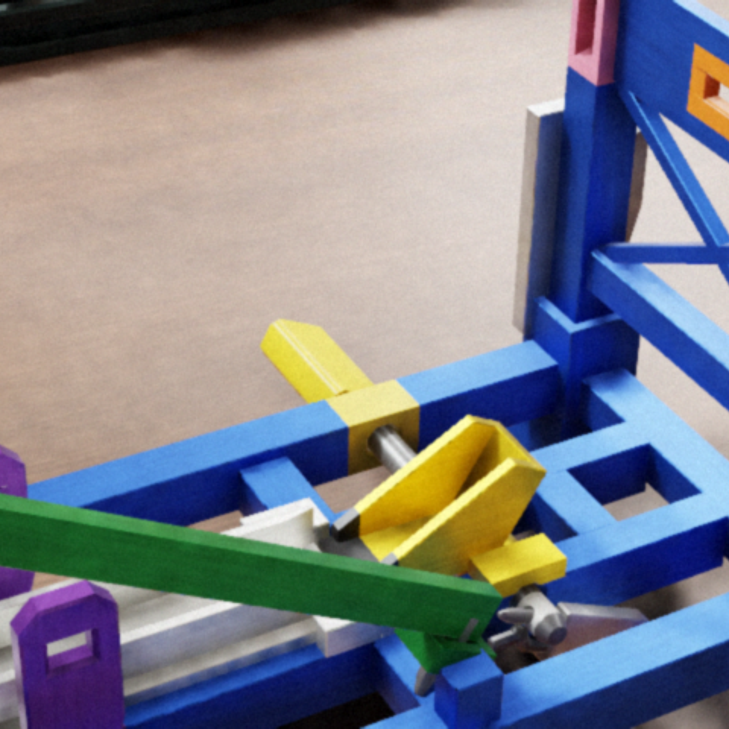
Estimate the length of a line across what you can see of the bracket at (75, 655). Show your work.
Real size ~ 1.9 cm
Edges: (13, 660), (121, 653)
Apparent size = sqrt((121 - 13)**2 + (660 - 653)**2) = 108 px
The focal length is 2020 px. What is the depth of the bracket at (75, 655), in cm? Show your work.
Depth = focal length * real size / apparent size = 2020 * 1.9 / 108 = 35.5 cm
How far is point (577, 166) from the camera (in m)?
0.45
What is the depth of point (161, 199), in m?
0.59
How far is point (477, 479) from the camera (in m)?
0.42
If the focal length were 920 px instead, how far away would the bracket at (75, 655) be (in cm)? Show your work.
Depth = focal length * real size / apparent size = 920 * 1.9 / 108 = 16.2 cm
